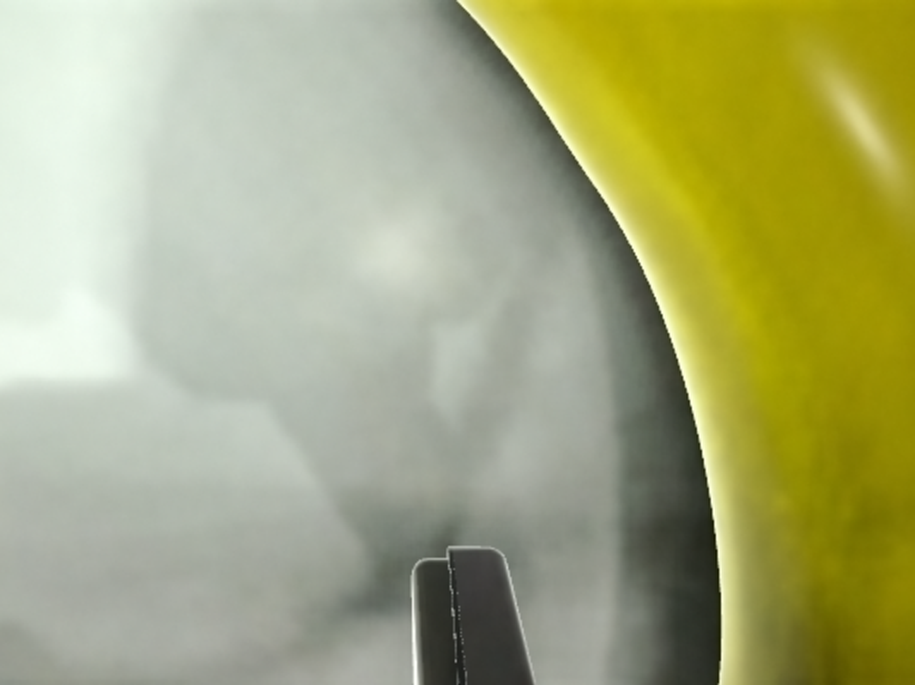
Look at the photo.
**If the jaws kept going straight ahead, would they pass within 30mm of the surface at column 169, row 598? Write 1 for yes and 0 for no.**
0

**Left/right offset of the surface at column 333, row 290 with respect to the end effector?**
16mm left.

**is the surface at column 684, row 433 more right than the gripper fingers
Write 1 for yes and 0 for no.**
1

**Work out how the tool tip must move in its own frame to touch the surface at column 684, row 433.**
30mm right, 20mm up, 11mm forward.

